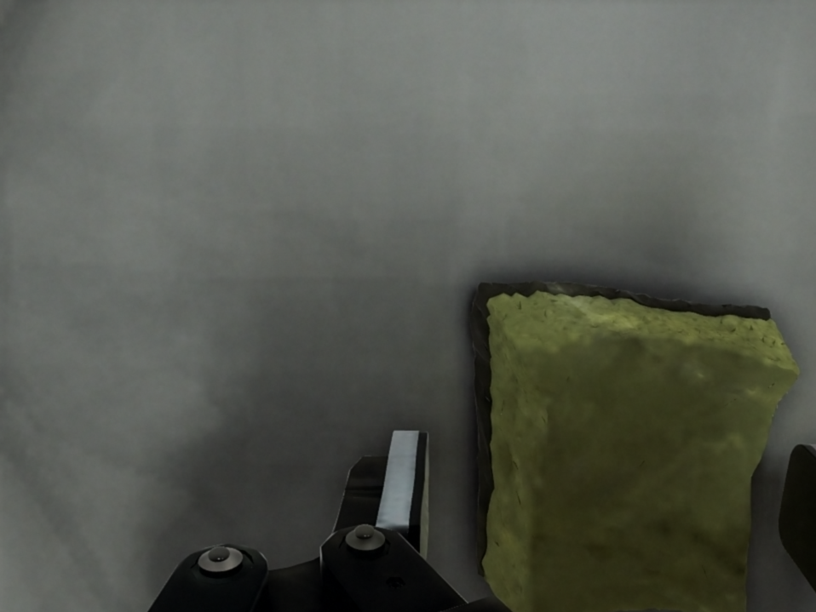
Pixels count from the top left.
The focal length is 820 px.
How far should the hand move laterally to line up with the surface at (x=94, y=323)?
=> I need to move sideways to line up with the surface at (x=94, y=323), and the move is 10.3 cm left.
Shift needed to aim at the surface at (x=318, y=253), excluding any forward motion?
=> For a straight-on approach to the surface at (x=318, y=253), shift the end effector 5.6 cm left and 4.2 cm up.
How far does the hand have to reach forward to get level with the surface at (x=318, y=253)?
=> The remaining forward travel before the fingers are even with the surface at (x=318, y=253) is 1.0 cm.
In the tool frame, what's the up-or-down component of the offset to the surface at (x=94, y=323) from the tool axis?
=> The tool-frame vertical offset from the gripper line to the surface at (x=94, y=323) comes out to 2.7 cm up.
tcp to the surface at (x=94, y=323) along the approach axis, how far
=> Moving straight along its axis, the tool tip reaches the level of the surface at (x=94, y=323) after 1.0 cm.
